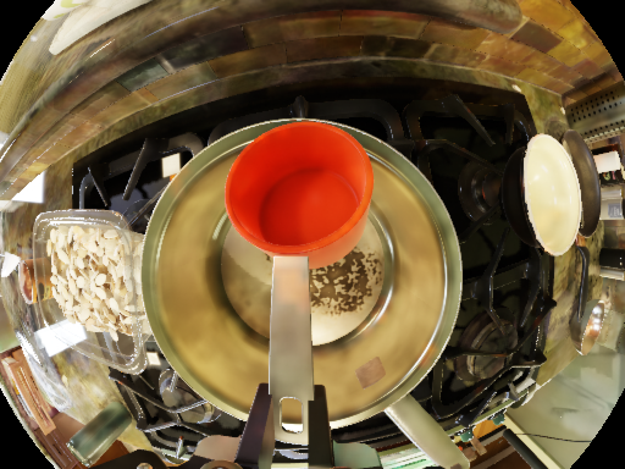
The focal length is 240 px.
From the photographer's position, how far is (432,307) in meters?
0.125

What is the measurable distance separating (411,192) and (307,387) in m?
0.100

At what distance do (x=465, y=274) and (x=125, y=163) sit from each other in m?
0.452

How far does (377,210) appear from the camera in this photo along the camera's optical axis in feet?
0.616

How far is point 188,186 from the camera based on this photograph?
0.365 feet

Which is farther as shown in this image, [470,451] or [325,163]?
[470,451]

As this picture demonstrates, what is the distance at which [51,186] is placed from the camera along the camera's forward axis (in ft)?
0.849

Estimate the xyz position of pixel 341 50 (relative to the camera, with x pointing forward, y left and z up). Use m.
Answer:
(0.238, -0.036, 0.231)

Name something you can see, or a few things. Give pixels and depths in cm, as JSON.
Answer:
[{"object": "round cream dish", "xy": [546, 220], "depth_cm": 17.7}, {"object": "dark frying pan", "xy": [580, 241], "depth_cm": 23.4}, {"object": "tall metallic canister", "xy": [116, 417], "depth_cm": 23.2}, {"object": "stovetop grate", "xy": [436, 408], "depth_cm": 22.7}, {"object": "red measuring cup", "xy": [313, 182], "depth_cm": 11.2}]

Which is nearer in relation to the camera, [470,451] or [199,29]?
[199,29]

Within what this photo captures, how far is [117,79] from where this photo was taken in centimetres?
17.5

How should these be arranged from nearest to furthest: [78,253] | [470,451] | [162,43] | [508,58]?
1. [162,43]
2. [78,253]
3. [508,58]
4. [470,451]

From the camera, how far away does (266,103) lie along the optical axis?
0.827 ft

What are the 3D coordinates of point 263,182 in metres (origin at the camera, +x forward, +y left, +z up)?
(0.106, 0.023, 0.024)

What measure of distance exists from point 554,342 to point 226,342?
582 mm

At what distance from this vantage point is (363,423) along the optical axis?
26.7 centimetres

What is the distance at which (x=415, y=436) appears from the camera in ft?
0.400

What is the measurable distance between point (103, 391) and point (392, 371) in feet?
1.750
